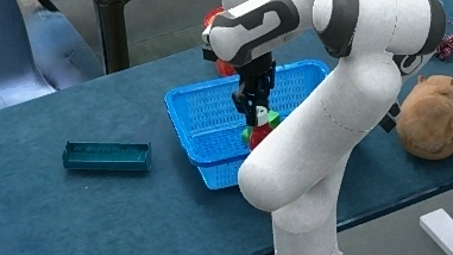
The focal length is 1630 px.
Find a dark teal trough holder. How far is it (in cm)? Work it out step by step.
Pixel: (114, 154)
Edge pixels: (63, 154), (151, 155)
Apparent span = √((151 − 63)² + (155 − 154)²) = 88 px
Actual span ≈ 18.1 cm
Depth = focal length × actual span ÷ apparent span = 1630 × 18.1 ÷ 88 = 335.3 cm
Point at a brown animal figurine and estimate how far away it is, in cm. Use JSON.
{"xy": [431, 134], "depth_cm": 323.7}
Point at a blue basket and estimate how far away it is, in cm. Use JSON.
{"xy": [208, 170], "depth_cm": 319.8}
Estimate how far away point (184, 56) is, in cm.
365.2
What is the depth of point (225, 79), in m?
3.384
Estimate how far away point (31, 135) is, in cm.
343.2
